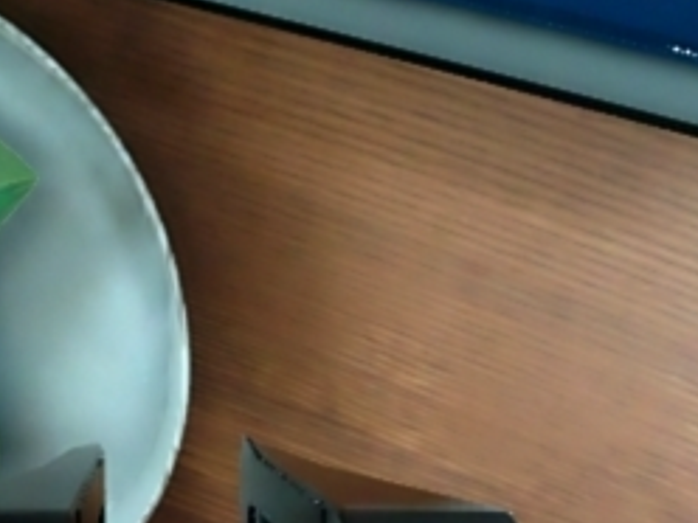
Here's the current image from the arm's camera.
Taking depth into account, what's the distance between the spot at (662, 260) and the spot at (643, 515)? I need it in metres.
=> roughly 0.062 m
the depth at the spot at (626, 456)? I need it in metres.
=> Depth: 0.250 m.
Let me know the depth of the spot at (662, 260). I need it in metres.
=> I'd say 0.236 m.
What's the camera depth reading for the spot at (181, 184)? I need it in metres.
=> The spot at (181, 184) sits about 0.245 m away.
The spot at (43, 125) is how far from the camera? I need it in metres.
=> Looks like 0.239 m.
Where along the depth axis is the spot at (572, 178), counting from the camera? I need it in metres.
=> I'd estimate 0.233 m.
